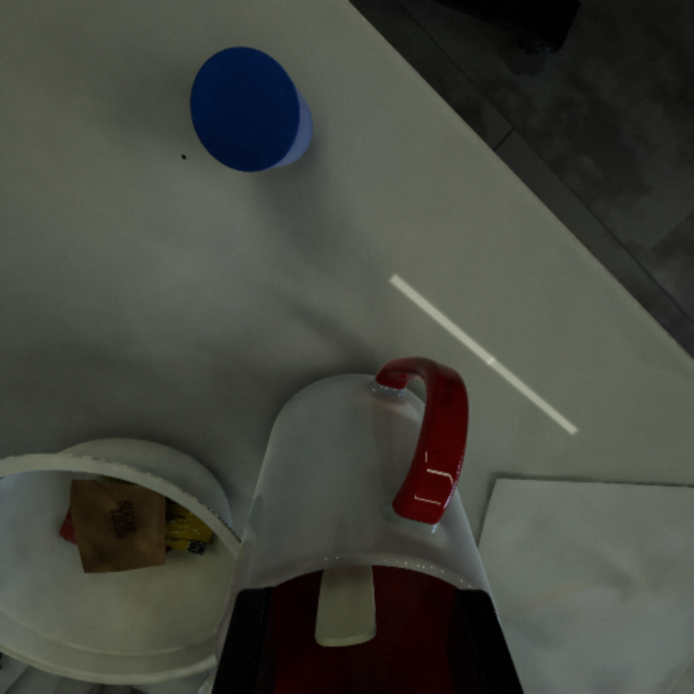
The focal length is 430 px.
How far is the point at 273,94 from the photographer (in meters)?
0.114

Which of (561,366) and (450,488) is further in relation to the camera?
(561,366)

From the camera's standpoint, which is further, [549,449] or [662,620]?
[662,620]

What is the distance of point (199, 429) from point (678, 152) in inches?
47.13

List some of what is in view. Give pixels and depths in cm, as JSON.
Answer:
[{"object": "blue cylinder", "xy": [269, 132], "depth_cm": 11.8}, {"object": "brown sugar packet", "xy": [130, 536], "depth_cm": 22.6}, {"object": "white utensil", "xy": [350, 602], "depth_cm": 9.9}]

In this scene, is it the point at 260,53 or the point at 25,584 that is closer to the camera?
the point at 260,53

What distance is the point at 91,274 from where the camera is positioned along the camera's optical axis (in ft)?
0.637

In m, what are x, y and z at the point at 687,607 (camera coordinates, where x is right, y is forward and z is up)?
(0.229, 0.287, -0.175)

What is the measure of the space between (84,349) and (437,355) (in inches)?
6.81

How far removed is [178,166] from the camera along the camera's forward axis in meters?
0.176

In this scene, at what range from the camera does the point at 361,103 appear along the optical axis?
0.546 ft

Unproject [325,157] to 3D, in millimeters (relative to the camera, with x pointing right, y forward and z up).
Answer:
(-9, 174, 77)

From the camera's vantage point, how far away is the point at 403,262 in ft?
0.631

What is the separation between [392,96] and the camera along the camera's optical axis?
0.166m

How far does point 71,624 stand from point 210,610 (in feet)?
0.255

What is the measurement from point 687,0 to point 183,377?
1.205 m

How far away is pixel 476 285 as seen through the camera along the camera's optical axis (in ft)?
0.645

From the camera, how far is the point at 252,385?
0.218 meters
